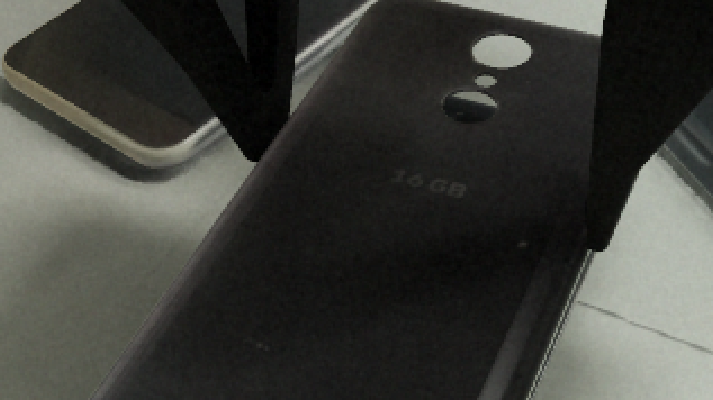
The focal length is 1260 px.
**Question:** Say which is nearer to the lens: the dark phone back cover seen at (307, 351) or the spot at (403, 131).
**Answer:** the dark phone back cover seen at (307, 351)

**Question:** How far does the camera sit from the spot at (142, 389)?
**Answer:** 21.8 cm

**Question:** Report the depth value at the spot at (158, 331).
**Answer:** 22.8 cm

**Question:** Let me know the depth of the spot at (417, 320).
**Answer:** 22.7 cm

**Question:** Could you check if the spot at (518, 313) is closer to the camera than 10 cm?
**Answer:** no

**Question:** Tell me the distance from the camera to the spot at (471, 324).
**Answer:** 22.6 cm

**Question:** Along the viewing direction, how far away is the spot at (340, 394)?
**Answer:** 21.6 cm

